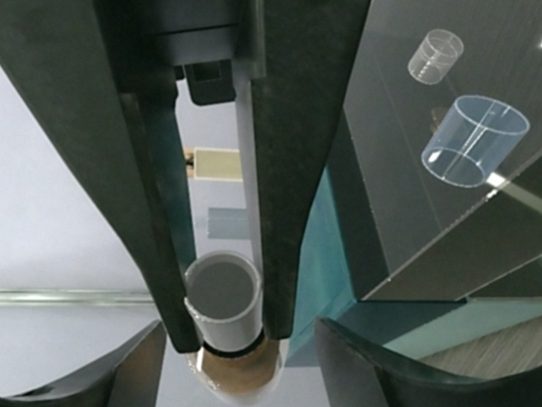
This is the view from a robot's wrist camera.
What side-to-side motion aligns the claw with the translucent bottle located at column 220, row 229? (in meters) 0.025 m to the left
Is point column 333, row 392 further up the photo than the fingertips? No
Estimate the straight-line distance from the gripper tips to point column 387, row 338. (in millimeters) 206 mm
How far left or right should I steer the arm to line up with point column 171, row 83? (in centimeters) 2.8 cm to the left
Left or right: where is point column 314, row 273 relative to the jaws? Right
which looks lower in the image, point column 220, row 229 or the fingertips The fingertips
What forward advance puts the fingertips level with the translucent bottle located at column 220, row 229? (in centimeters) 22.9 cm
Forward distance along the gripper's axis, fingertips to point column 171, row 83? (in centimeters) 5.5 cm
